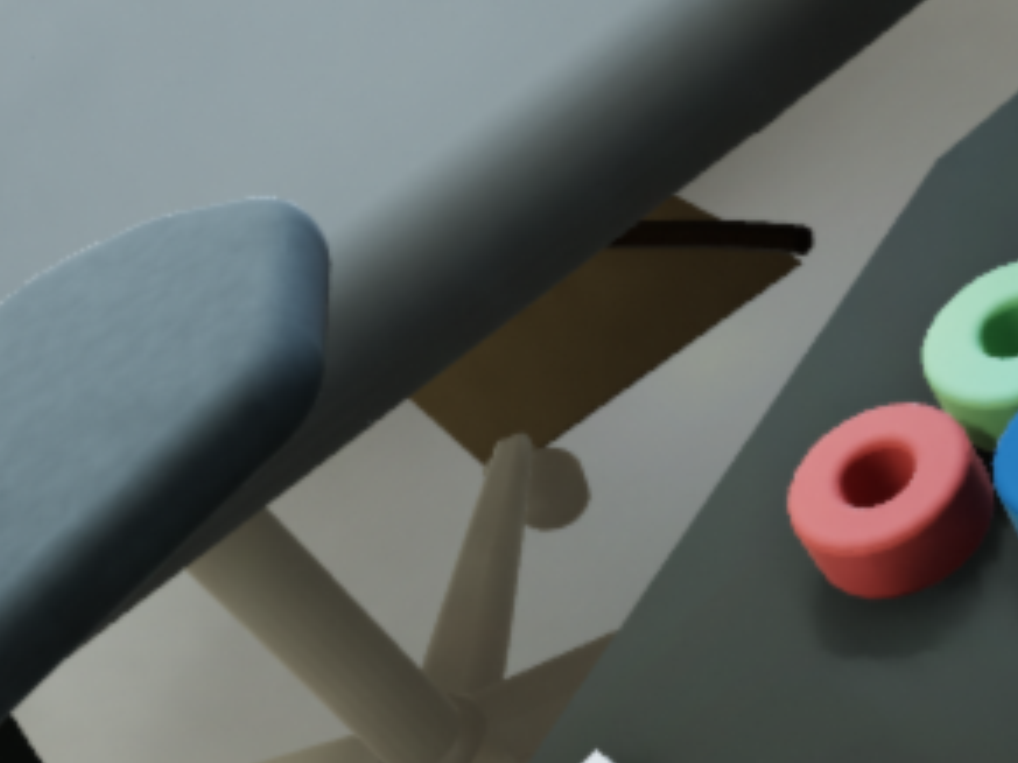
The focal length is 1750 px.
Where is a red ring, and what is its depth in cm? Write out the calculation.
Pixel: (886, 484)
Opposite edges: (804, 545), (979, 458)
Span in pixels = √((979 − 804)² + (545 − 458)²) = 195 px
Real span ≈ 3.4 cm
Distance from the camera = focal length × real span / span in pixels = 1750 × 3.4 / 195 = 30.5 cm
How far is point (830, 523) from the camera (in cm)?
30.6
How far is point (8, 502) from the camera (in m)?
0.372
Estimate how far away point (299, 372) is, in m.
0.378
